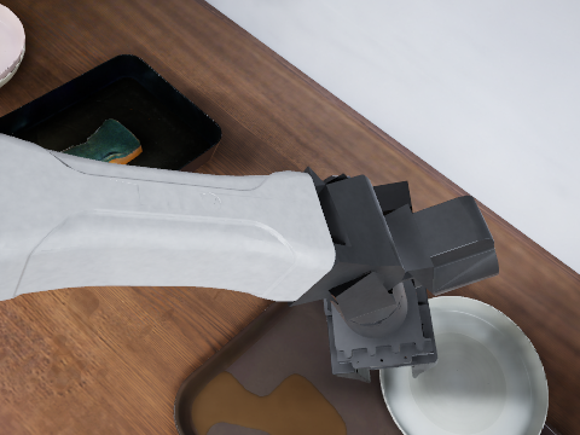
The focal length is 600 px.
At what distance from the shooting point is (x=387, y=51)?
0.779 m

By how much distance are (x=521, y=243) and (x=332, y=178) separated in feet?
1.675

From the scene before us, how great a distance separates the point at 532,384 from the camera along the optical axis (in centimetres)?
66.8

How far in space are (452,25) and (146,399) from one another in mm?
532

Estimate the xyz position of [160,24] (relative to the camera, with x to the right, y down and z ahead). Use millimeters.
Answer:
(-192, -285, 885)

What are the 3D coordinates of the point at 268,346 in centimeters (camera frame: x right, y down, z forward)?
(-2.3, 13.9, 65.1)

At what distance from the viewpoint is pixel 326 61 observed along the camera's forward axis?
2.801 ft

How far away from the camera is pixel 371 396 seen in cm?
64.5

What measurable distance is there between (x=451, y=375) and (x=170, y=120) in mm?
462

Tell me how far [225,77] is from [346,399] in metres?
0.473

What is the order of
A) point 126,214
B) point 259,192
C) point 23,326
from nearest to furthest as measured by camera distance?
1. point 126,214
2. point 259,192
3. point 23,326

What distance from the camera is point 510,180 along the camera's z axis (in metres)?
0.781

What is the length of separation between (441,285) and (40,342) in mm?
409

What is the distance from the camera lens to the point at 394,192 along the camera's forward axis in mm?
521

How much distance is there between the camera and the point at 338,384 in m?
0.645

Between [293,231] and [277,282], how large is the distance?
0.111 feet

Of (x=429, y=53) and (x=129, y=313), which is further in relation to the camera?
(x=429, y=53)

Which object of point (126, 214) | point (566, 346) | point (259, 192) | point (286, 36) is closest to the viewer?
point (126, 214)

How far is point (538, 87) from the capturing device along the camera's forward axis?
0.680m

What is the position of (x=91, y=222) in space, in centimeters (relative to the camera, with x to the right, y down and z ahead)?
(-8.9, 0.2, 26.7)

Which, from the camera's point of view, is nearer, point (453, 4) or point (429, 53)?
point (453, 4)

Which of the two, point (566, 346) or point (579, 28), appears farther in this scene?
point (566, 346)

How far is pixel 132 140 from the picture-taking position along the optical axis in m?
0.723
